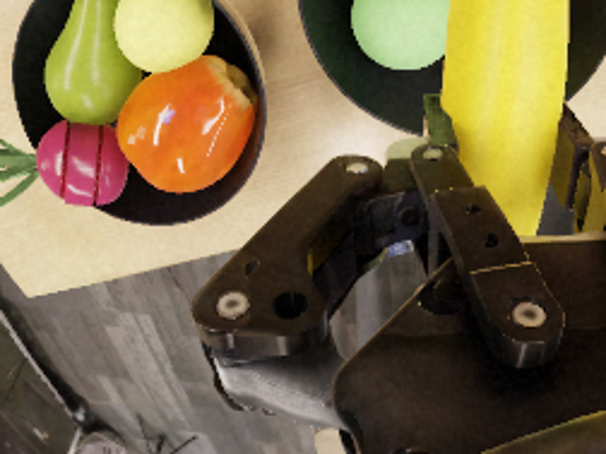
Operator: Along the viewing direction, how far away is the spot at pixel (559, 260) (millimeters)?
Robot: Approximately 83 mm
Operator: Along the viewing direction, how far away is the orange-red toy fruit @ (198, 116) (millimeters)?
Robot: Approximately 261 mm
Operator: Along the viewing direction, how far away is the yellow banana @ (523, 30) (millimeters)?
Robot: Approximately 112 mm
